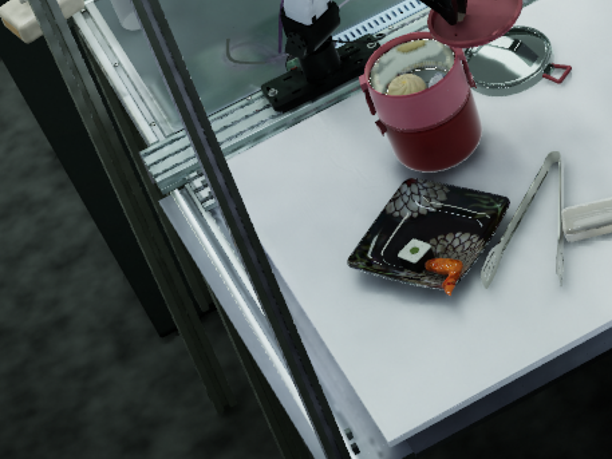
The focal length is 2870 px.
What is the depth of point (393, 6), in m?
4.708
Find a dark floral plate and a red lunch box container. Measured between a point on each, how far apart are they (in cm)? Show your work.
Dark floral plate: pixel (414, 204), depth ~ 431.1 cm
Red lunch box container: pixel (431, 154), depth ~ 433.0 cm
Difference across the image ~ 7.7 cm
Depth difference = 433.0 - 431.1 = 1.9 cm
Straight-line distance = sqrt(difference across the image**2 + depth difference**2) = sqrt(7.7**2 + 1.9**2) = 7.9 cm
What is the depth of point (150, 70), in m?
4.735
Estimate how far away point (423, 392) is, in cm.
402.0
